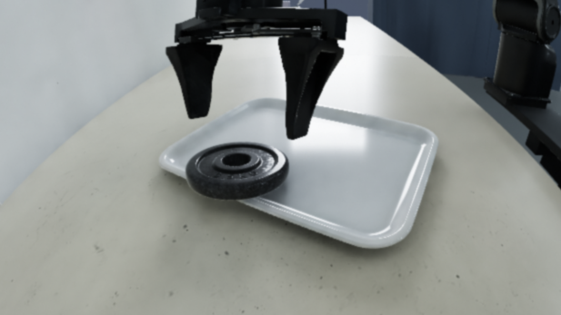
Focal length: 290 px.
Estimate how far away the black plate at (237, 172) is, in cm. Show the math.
Real span ≈ 8.7 cm
Opposite edges: (185, 171), (288, 171)
Span in pixels = 288 − 185 = 103 px
Distance = focal length × real span ÷ span in pixels = 290 × 8.7 ÷ 103 = 24.5 cm
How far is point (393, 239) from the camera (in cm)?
18.3
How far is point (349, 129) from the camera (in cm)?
33.3
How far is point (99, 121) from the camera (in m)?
0.440
